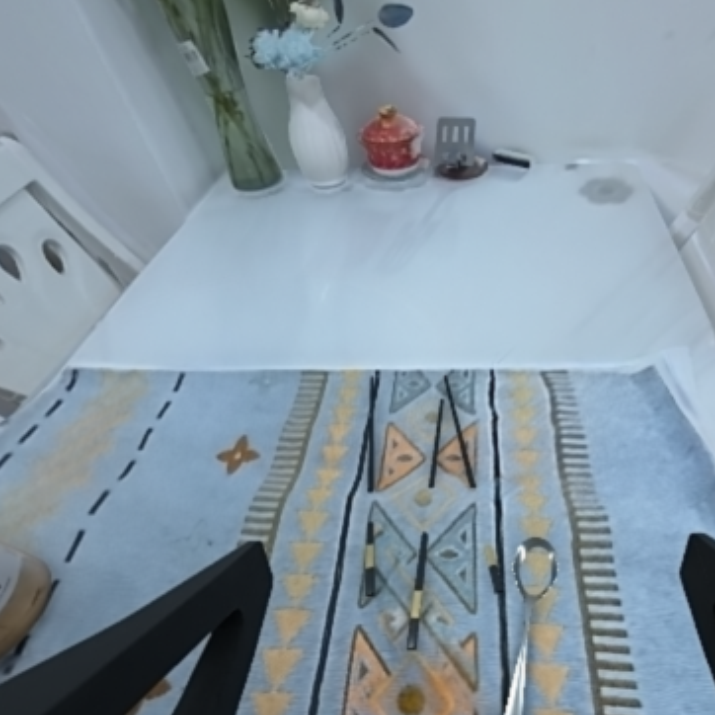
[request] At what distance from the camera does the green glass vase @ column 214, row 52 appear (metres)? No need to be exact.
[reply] 0.82
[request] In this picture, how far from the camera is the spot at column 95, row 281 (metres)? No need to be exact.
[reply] 0.85
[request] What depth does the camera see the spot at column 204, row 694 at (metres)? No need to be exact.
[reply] 0.09
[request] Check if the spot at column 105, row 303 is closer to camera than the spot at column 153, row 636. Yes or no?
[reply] no
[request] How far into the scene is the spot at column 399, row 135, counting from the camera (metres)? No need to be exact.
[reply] 0.82
